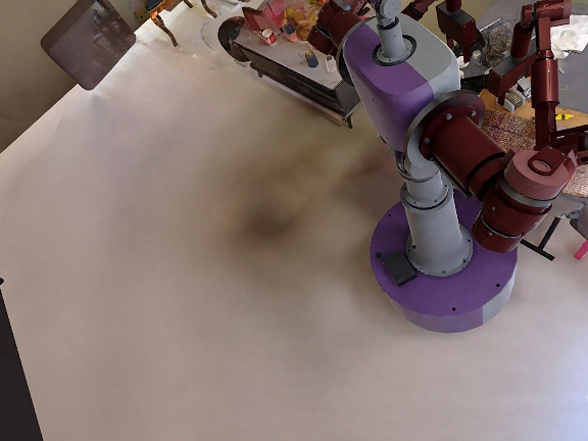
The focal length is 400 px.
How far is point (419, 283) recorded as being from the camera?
152.6cm

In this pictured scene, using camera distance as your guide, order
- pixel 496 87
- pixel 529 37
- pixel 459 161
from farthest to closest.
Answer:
pixel 496 87, pixel 529 37, pixel 459 161

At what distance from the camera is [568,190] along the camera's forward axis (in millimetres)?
1063

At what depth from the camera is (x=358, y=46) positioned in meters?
0.856

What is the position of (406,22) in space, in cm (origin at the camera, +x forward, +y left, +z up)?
(83.2, -24.2, 41.9)

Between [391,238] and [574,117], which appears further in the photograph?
[391,238]

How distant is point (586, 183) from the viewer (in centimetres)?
104.7

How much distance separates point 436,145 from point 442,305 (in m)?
0.881

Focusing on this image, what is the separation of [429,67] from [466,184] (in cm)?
23.3

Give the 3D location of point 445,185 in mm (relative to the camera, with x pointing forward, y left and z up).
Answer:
(1196, -468, 108)

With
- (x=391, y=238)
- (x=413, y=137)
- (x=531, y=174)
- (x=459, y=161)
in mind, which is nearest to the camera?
(x=531, y=174)

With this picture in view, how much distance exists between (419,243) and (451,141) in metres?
0.747

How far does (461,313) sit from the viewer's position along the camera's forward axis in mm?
1411

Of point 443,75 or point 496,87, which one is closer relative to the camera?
point 443,75

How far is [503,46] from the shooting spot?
1340 millimetres

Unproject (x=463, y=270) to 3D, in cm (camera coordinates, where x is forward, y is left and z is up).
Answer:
(148.1, -65.0, -18.8)

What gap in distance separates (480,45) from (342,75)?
0.763m

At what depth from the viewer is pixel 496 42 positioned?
136.2 cm

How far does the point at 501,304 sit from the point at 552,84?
0.918 metres

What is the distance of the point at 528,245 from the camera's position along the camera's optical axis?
1.701m

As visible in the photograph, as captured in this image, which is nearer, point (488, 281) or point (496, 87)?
point (496, 87)

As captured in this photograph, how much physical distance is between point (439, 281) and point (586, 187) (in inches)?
23.78

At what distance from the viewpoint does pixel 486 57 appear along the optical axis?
1384 millimetres
